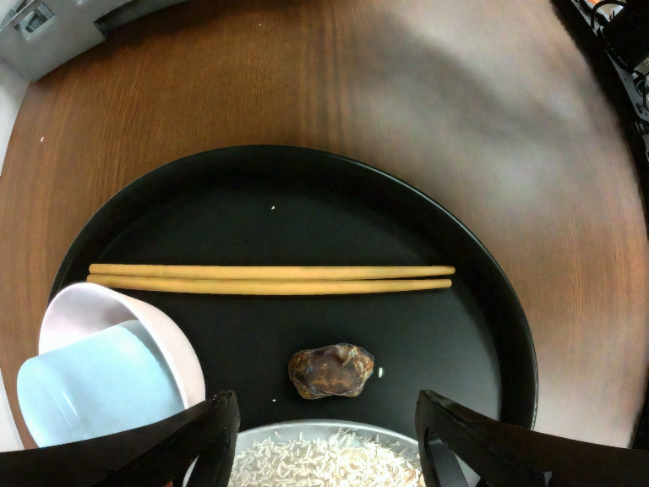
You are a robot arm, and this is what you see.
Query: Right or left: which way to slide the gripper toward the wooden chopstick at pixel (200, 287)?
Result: That's left.
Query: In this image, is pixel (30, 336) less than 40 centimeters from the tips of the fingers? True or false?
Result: true
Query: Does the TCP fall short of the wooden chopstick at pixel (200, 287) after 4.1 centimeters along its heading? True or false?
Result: true
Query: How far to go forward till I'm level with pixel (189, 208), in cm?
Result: Around 9.4 centimeters forward.
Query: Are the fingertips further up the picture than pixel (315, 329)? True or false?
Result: False.
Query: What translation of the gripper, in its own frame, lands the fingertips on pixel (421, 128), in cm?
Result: Move the gripper 6.4 centimeters right, 11.5 centimeters up and 11.2 centimeters forward.
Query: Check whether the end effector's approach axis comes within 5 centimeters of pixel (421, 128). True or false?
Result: false
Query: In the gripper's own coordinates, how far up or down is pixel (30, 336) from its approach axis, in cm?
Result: The TCP, moving up or down in the tool frame to center on pixel (30, 336), needs to go 4.6 centimeters down.
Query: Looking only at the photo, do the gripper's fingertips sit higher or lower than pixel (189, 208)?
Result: In the photo, the gripper's fingertips appear lower than pixel (189, 208).
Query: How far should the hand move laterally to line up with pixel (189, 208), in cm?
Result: It comes to 8.4 centimeters left.
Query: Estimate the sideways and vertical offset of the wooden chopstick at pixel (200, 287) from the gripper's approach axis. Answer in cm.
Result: It's 7.0 centimeters left and 1.8 centimeters up.
